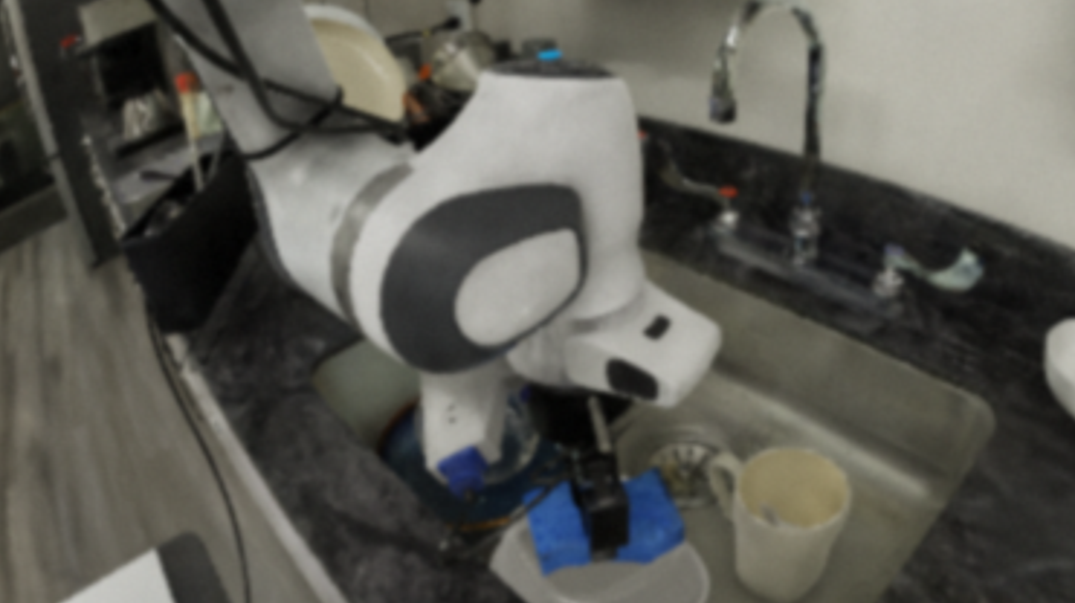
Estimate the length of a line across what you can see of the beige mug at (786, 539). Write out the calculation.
True size ≈ 13.3 cm
Opposite edges: (776, 446), (793, 602)
Size in pixels = √((793 − 776)² + (602 − 446)²) = 157 px
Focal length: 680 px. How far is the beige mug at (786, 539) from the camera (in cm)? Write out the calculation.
Distance from the camera = focal length × true size ÷ size in pixels = 680 × 13.3 ÷ 157 = 57.6 cm
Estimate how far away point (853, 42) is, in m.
0.60
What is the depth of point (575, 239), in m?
0.31
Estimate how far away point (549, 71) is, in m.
0.30
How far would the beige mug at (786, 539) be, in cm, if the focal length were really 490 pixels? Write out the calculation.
Distance from the camera = focal length × true size ÷ size in pixels = 490 × 13.3 ÷ 157 = 41.5 cm
